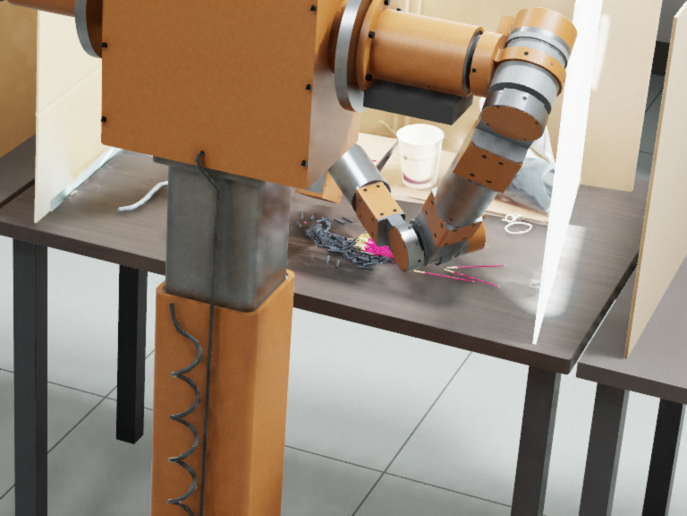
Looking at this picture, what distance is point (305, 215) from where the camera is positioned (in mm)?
3128

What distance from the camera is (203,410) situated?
8.358ft

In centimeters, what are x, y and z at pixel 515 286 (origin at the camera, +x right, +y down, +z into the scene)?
(25.4, 4.2, 295.8)

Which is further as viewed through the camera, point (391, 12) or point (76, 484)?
point (76, 484)

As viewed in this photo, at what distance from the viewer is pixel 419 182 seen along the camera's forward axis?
322.7cm

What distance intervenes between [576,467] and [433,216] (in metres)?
1.51

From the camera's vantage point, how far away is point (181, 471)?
8.530ft

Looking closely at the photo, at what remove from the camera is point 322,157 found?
7.780 feet

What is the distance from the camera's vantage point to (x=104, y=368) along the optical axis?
413.7 cm

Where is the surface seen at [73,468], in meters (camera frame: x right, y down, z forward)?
(-0.510, 0.397, 3.795)

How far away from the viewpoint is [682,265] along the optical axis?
10.031 feet

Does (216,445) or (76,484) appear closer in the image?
(216,445)

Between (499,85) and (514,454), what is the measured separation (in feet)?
5.91

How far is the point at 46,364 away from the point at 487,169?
1.12m

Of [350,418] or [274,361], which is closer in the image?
[274,361]

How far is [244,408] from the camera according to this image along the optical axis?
2.52 metres

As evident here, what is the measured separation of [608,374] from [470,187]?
503 mm
